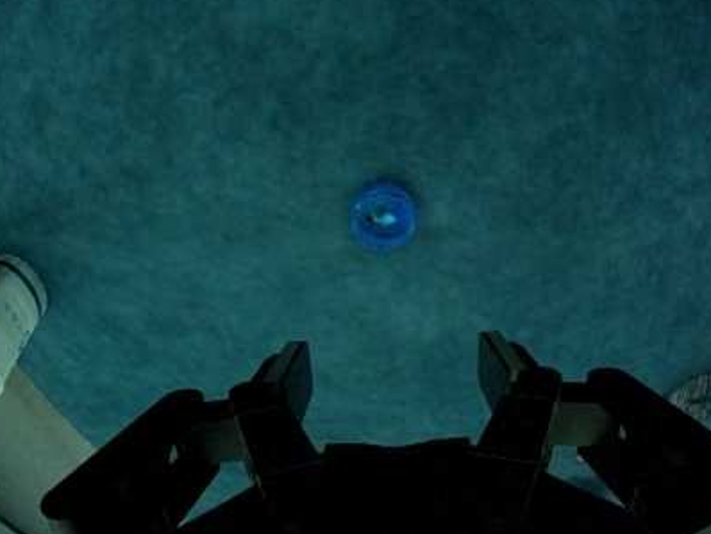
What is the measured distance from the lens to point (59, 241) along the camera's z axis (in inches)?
8.86

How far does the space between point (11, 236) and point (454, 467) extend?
0.300 metres

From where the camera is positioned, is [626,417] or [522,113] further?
[522,113]

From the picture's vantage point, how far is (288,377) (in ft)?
0.405

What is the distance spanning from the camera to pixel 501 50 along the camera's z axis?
0.162 metres

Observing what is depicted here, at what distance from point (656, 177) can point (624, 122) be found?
41 millimetres

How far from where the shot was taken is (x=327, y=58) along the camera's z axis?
168 millimetres

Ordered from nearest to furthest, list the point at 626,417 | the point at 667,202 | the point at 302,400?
1. the point at 626,417
2. the point at 302,400
3. the point at 667,202

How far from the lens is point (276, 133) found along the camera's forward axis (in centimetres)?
18.7

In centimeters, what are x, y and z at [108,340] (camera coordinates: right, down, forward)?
(-17.7, 5.4, 26.8)

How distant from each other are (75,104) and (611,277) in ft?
1.040

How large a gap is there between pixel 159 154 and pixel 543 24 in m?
0.192

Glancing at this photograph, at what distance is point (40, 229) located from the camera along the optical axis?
22.1cm

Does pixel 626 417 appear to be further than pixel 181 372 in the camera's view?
No

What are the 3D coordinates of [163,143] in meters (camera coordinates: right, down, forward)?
(-0.096, -0.060, 0.191)

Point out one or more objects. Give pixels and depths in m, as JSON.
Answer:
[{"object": "blue bottle cap", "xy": [381, 225], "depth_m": 0.210}]

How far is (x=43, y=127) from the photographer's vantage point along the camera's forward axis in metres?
0.185

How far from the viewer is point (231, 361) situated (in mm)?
270
